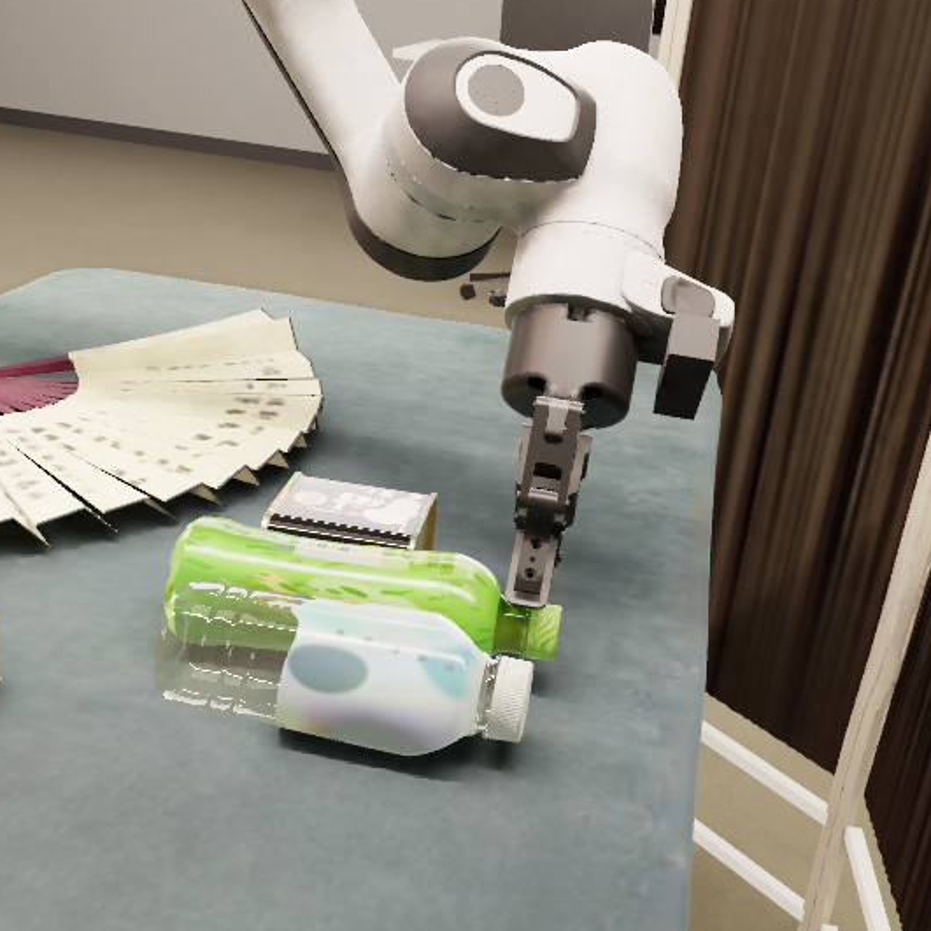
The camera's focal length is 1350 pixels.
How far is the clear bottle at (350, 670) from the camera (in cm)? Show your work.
Actual size ~ 16.3 cm
Endpoints: (156, 635), (492, 697)
Apparent size = sqrt((492 - 156)**2 + (697 - 635)**2) = 342 px
Depth = focal length * actual size / apparent size = 1350 * 16.3 / 342 = 64.3 cm
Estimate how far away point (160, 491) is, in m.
0.868
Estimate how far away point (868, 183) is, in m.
1.454
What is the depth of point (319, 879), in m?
0.565
